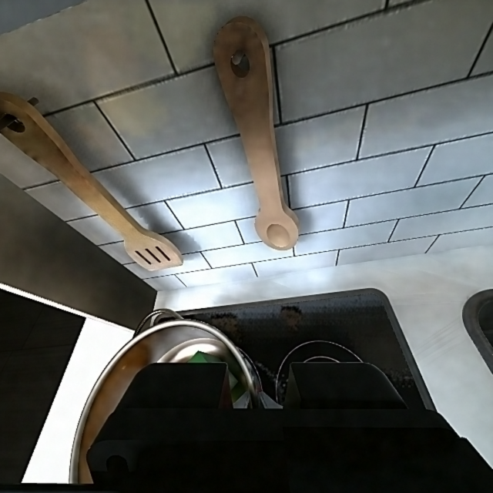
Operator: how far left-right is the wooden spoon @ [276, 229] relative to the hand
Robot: 0.019 m to the right.
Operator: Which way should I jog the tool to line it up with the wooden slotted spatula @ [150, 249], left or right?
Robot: Left.
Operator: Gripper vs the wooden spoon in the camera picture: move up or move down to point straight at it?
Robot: Up.
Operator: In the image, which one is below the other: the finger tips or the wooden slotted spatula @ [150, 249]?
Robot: The finger tips.
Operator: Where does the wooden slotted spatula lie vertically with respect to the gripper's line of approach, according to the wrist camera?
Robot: 0.076 m up.
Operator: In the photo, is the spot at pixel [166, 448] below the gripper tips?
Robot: Yes.
